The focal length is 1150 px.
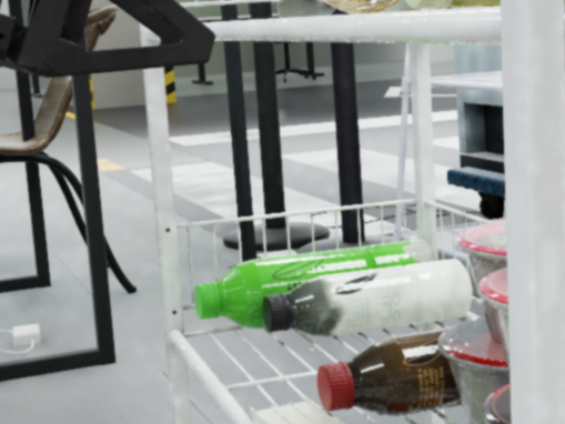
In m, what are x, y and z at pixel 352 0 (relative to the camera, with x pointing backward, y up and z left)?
(-0.820, 0.151, -0.050)

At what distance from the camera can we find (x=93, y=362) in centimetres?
226.4

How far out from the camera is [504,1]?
34.7 cm

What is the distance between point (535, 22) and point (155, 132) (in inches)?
27.26

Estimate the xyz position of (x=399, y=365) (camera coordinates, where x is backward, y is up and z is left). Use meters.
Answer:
(-0.755, -0.101, -0.077)

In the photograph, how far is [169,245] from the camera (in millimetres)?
1024

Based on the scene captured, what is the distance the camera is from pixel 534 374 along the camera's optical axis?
35.6cm

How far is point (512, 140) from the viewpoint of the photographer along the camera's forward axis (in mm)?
351

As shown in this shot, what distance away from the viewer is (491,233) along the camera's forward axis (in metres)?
0.708

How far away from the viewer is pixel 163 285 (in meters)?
1.029

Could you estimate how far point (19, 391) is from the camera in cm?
214.6
